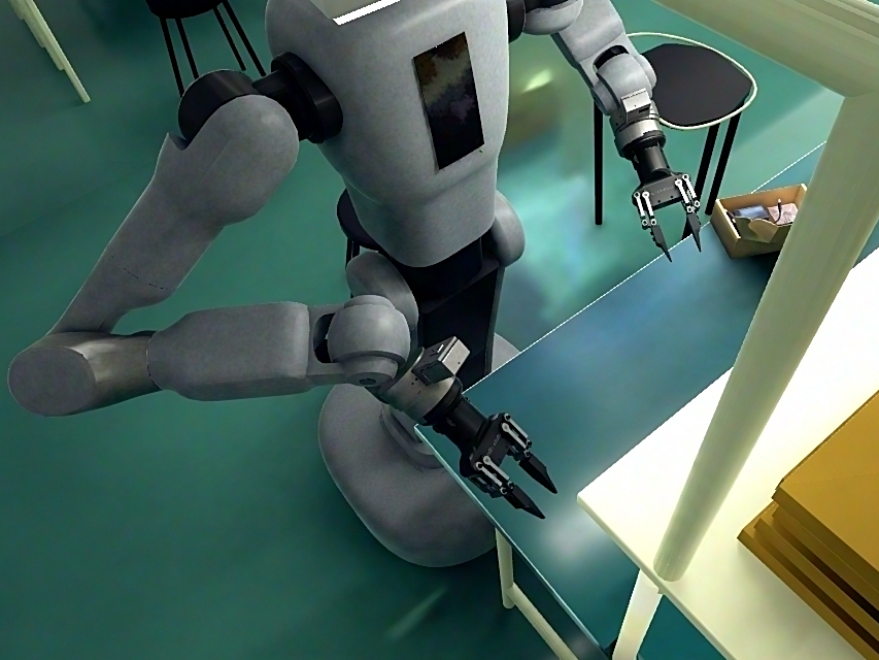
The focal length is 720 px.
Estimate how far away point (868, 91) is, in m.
0.228
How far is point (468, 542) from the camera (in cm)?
158.8
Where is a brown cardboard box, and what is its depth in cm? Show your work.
Location: (752, 242)
Edge pixels: (756, 192), (767, 252)
Span in pixels = √((767 - 756)² + (252 - 192)²) = 61 px
Real span ≈ 11.6 cm
Depth = focal length · real span / span in pixels = 720 · 11.6 / 61 = 136.9 cm
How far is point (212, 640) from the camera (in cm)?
168.4
